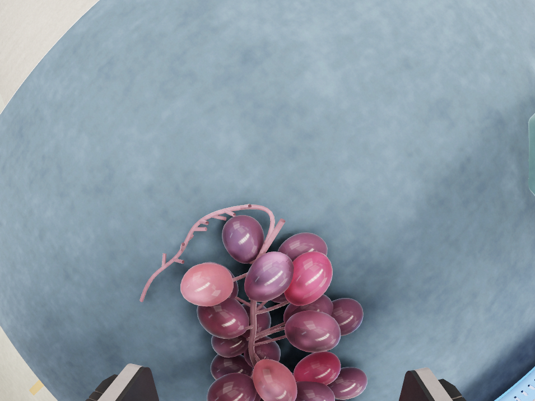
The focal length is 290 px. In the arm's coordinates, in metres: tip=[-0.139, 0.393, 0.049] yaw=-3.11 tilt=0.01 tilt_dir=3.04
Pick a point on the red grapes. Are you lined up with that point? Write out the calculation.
Red grapes: pixel (257, 398)
Where the gripper would land: (279, 316)
Gap right in the image ≈ -0.011 m
Gap up in the image ≈ -0.039 m
Image right, in the arm's axes = (cos(yaw), sin(yaw)) = (cos(-3.11), sin(-3.11)) = (-1.000, -0.032)
Image up, in the arm's axes = (-sin(yaw), cos(yaw)) = (0.032, -1.000)
Move = gap right × image right + gap up × image up = -0.011 × (-1.000, -0.032) + (-0.039) × (0.032, -1.000) = (0.010, 0.039) m
New position = tip + move = (-0.139, 0.393) + (0.010, 0.039) = (-0.129, 0.432) m
Distance to move = √(0.010² + 0.039²) = 0.040 m
Lined up (within 0.02 m)? 0.040 ≥ 0.02, so no
